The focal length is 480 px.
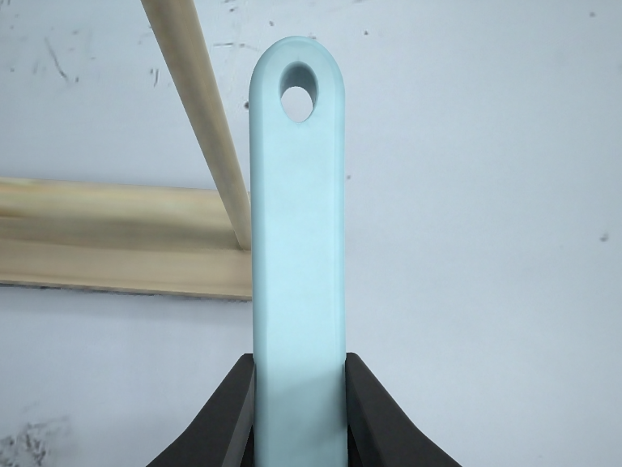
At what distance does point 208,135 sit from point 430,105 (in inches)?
10.08

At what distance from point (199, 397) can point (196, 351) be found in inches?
1.20

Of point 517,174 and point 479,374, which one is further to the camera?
point 517,174

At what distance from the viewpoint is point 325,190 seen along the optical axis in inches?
4.17

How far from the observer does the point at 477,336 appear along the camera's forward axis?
1.106 ft

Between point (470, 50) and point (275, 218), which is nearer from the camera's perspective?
point (275, 218)

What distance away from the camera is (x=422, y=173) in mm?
382

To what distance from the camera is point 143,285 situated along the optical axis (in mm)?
328

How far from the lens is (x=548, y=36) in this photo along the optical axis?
43.3cm

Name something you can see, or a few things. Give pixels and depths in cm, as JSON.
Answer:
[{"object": "wooden hanging rack", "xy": [201, 241], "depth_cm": 34.0}, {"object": "light blue spatula", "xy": [300, 332], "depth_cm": 9.9}]

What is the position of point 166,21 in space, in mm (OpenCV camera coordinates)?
(-44, -64, 144)

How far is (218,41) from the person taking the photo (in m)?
0.426

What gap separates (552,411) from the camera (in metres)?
0.320

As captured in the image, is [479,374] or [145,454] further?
[479,374]

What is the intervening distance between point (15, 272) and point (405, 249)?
0.277 m

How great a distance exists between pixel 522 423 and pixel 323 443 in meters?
0.274

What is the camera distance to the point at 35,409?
1.032ft

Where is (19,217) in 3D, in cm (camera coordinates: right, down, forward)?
(-21.0, -1.1, 34.3)
